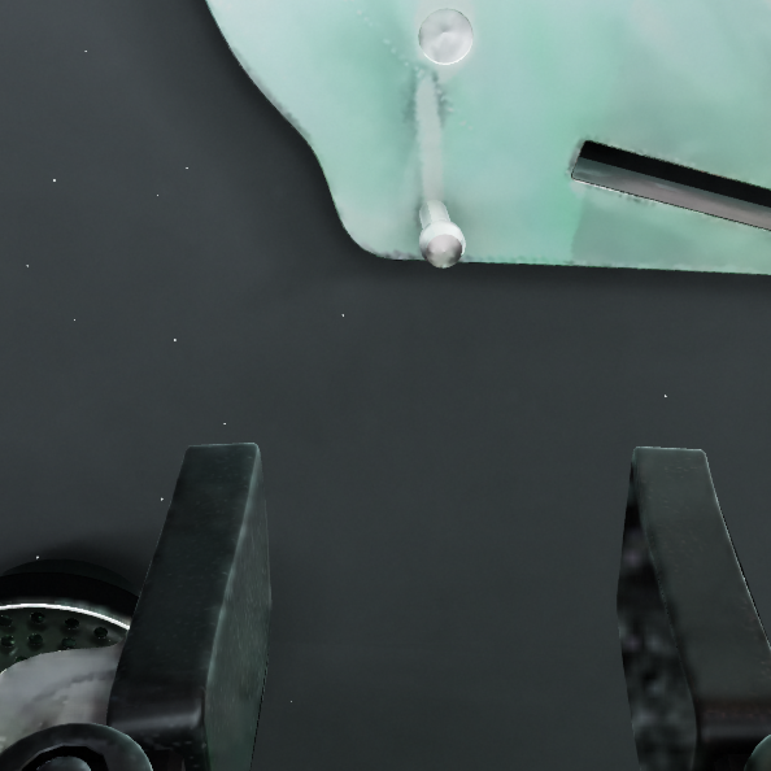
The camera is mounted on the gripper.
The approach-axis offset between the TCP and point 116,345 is 8 in.
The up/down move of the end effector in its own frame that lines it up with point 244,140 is 1 in down.
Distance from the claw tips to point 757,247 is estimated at 9 in.
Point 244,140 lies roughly 8 in from the fingertips.
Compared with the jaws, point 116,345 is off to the left.
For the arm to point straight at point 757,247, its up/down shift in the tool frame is 2 in down.
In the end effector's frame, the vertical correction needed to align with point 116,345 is 3 in down.
